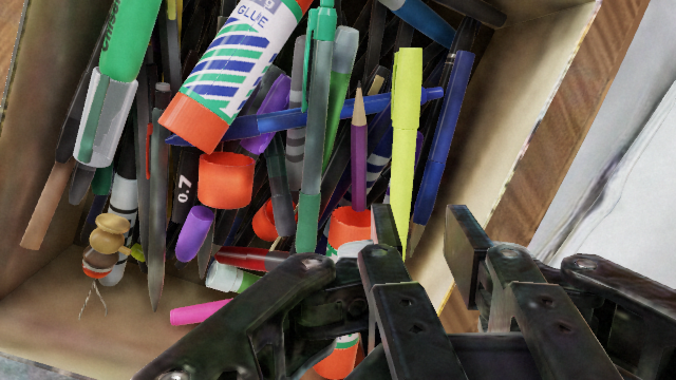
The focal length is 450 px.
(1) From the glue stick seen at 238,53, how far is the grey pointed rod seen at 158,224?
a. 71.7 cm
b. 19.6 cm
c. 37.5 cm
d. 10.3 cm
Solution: d
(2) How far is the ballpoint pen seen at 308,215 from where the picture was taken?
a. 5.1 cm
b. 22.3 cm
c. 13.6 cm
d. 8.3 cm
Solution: b
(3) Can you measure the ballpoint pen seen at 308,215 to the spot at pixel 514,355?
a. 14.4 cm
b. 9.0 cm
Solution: a
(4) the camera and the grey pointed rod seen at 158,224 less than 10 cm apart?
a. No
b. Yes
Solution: a
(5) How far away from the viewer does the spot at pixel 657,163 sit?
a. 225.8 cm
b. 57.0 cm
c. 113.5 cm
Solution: b
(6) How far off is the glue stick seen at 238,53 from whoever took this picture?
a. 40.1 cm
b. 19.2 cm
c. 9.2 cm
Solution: b
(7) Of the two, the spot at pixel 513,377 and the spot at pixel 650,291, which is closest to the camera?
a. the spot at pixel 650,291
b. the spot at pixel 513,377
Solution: b
